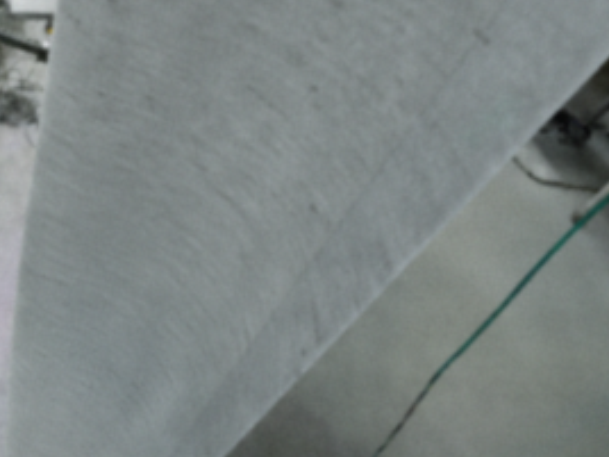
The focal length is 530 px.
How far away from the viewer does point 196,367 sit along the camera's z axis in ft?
0.98

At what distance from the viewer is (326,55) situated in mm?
193

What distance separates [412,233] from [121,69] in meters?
0.14

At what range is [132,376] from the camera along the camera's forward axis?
35.6 centimetres

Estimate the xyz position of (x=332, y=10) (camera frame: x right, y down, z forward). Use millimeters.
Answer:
(9, -76, 185)

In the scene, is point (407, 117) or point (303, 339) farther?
point (303, 339)

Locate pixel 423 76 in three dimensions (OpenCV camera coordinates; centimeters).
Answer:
(3.4, -4.7, 16.8)

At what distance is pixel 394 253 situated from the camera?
16.6cm

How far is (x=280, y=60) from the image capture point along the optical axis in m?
0.20

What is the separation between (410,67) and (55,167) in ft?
0.60

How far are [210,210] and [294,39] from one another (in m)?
0.10

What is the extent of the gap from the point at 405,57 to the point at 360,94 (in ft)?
0.07

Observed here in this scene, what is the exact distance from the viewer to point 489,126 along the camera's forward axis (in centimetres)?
14.3

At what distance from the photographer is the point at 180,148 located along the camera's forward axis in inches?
9.45

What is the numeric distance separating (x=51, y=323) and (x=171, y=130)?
195 millimetres

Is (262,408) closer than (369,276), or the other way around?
(369,276)

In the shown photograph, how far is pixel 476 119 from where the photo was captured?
0.486 feet

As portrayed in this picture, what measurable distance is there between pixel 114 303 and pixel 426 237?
0.753 ft

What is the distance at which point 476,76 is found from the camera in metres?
0.15

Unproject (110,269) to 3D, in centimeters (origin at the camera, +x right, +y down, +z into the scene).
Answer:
(-11.7, 2.4, 30.2)
